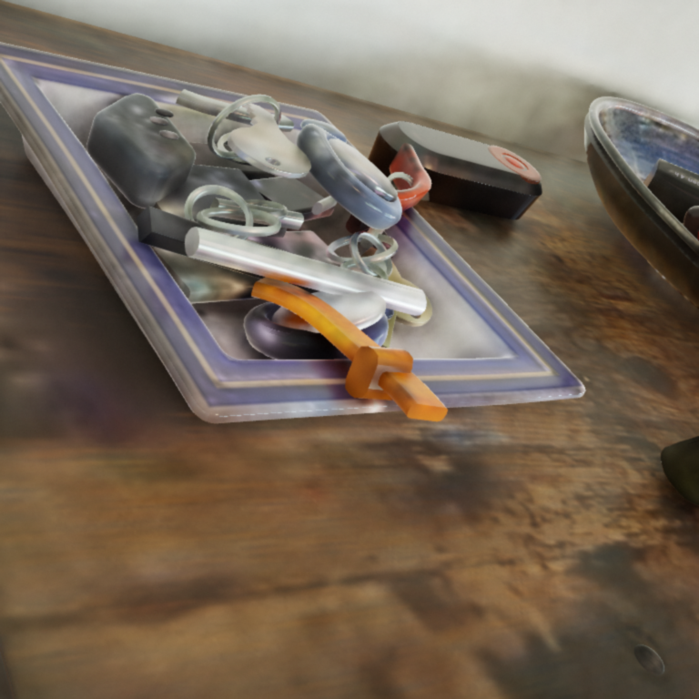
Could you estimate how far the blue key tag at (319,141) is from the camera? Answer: 274 mm
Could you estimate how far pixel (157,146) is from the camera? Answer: 277 mm
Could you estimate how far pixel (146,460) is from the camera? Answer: 216 mm
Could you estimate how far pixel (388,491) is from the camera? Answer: 249 mm
